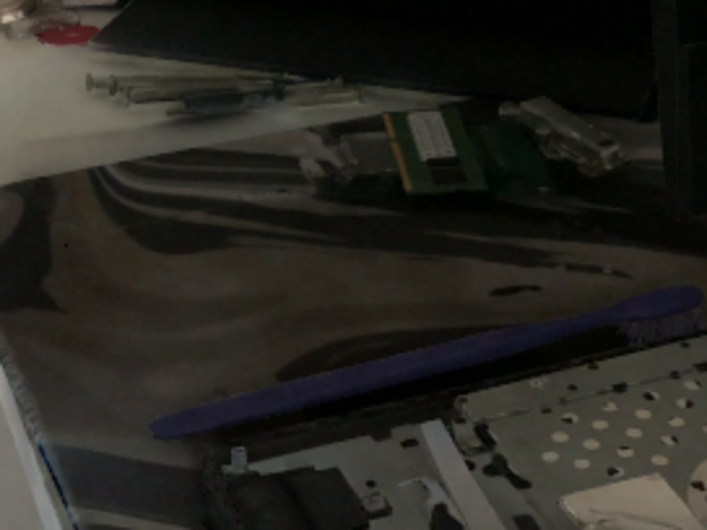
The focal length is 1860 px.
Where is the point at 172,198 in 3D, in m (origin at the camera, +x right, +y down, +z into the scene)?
(-0.068, -0.025, 0.699)

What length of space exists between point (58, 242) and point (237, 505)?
0.615 feet

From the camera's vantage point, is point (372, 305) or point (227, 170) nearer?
point (372, 305)

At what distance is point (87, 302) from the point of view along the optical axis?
63.6 cm

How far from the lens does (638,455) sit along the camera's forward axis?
0.537 meters

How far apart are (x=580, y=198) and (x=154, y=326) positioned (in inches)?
6.83

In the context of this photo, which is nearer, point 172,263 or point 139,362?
point 139,362

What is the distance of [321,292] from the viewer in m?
0.641

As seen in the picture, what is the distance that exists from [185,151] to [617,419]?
246 mm

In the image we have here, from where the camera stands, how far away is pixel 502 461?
53.5 cm

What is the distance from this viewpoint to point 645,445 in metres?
0.541

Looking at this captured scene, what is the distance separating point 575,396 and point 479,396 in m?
0.028

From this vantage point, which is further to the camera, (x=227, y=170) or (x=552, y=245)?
(x=227, y=170)

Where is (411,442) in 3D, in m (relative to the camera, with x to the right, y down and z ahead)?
(0.017, 0.051, 0.543)

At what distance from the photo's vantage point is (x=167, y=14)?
0.840m

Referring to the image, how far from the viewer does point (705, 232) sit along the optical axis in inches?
26.54

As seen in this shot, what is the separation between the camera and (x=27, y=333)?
619 mm
